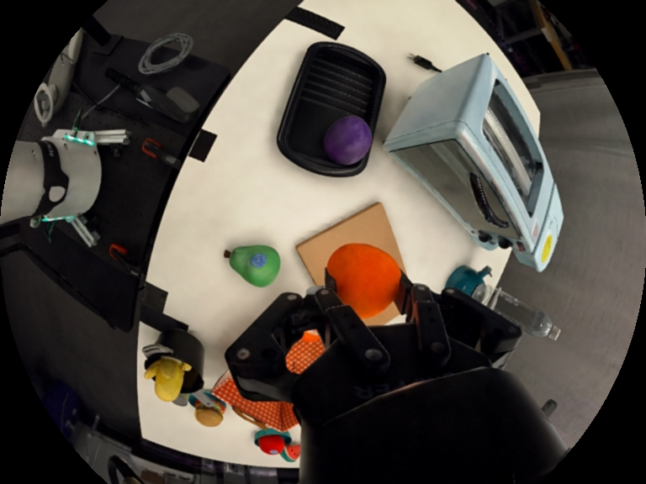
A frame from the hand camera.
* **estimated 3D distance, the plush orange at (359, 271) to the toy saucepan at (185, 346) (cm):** 35.7
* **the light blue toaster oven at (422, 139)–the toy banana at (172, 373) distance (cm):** 52.7
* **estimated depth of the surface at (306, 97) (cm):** 32.1
